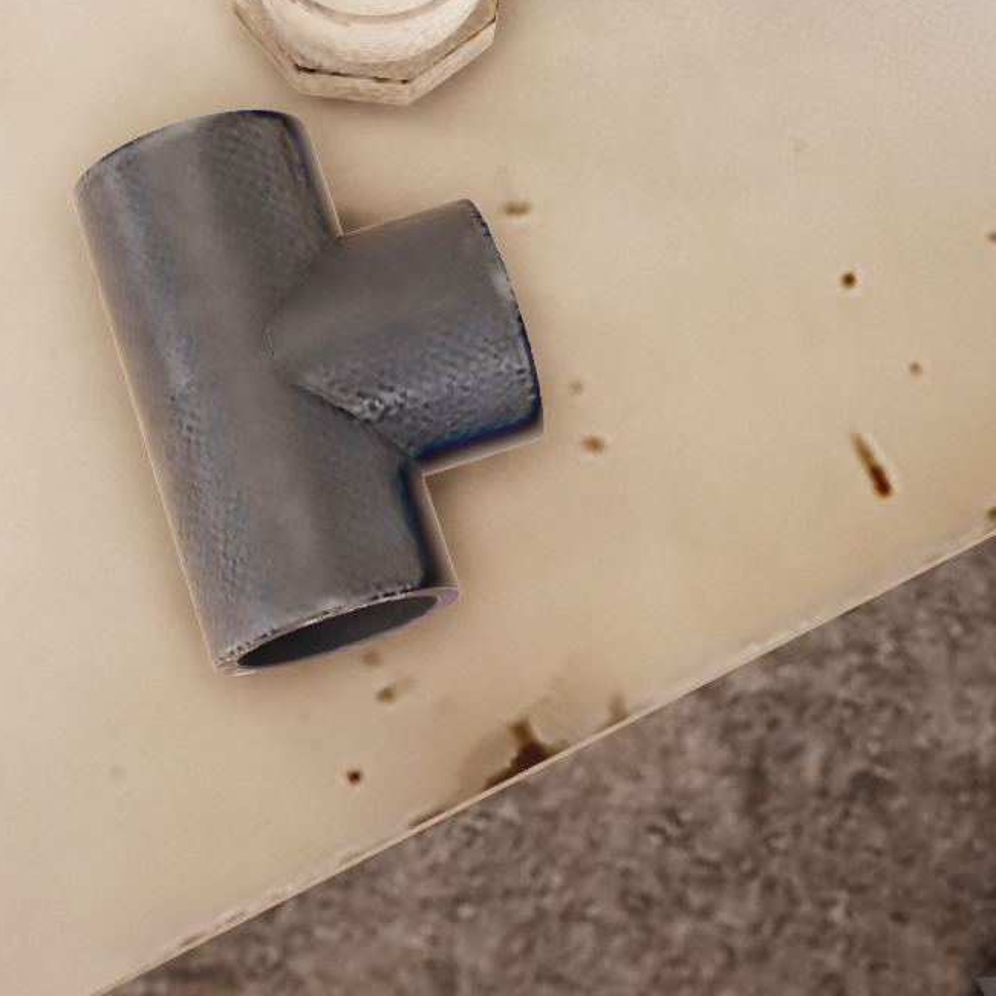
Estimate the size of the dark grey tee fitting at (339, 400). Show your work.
Actual size ≈ 7.1 cm
Opposite edges: (252, 110), (408, 627)
Size in pixels = √((408 - 252)² + (627 - 110)²) = 540 px
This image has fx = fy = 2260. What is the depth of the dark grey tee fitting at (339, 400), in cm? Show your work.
Distance = focal length × actual size / size in pixels = 2260 × 7.1 / 540 = 29.7 cm
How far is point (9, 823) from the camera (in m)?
0.301
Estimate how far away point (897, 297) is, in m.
0.323
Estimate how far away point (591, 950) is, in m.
1.015
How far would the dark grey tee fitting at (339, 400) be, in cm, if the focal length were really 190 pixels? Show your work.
Distance = focal length × actual size / size in pixels = 190 × 7.1 / 540 = 2.5 cm
